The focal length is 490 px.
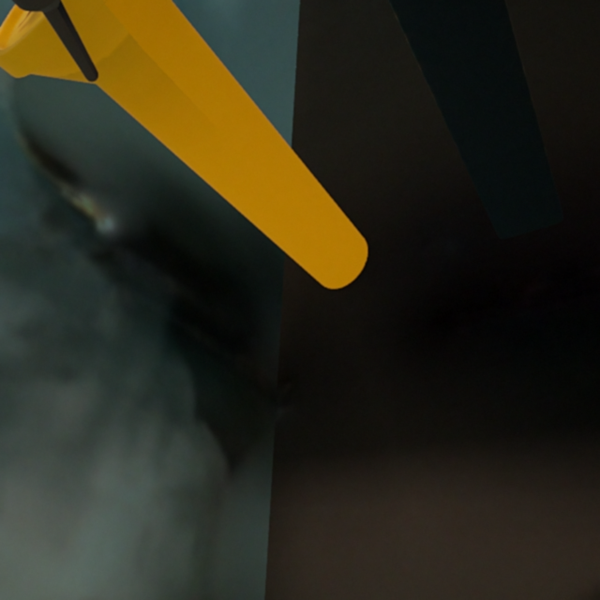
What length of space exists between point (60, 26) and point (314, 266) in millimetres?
249

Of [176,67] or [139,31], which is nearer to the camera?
[139,31]

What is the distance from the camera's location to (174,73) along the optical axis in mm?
262

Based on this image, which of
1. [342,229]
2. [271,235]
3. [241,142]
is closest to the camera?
[241,142]

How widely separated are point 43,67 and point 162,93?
2.30 inches

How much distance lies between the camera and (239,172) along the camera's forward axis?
0.31 meters

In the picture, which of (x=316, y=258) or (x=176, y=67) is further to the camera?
(x=316, y=258)

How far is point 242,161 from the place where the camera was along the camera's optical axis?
30.9 cm

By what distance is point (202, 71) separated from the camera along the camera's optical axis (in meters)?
0.27

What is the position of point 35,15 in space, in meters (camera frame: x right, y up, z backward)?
(-0.131, 0.141, -0.243)

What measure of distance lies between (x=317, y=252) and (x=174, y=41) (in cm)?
18.0

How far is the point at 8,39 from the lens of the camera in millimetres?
252

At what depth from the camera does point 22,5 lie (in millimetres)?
170

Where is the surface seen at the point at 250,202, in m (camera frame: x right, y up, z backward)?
(-0.034, 0.067, -0.334)

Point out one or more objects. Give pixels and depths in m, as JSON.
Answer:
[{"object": "yellow bar", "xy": [200, 126], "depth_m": 0.283}]

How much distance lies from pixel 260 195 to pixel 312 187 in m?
0.05

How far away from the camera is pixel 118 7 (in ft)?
0.72

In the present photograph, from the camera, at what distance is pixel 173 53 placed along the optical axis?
0.846 ft
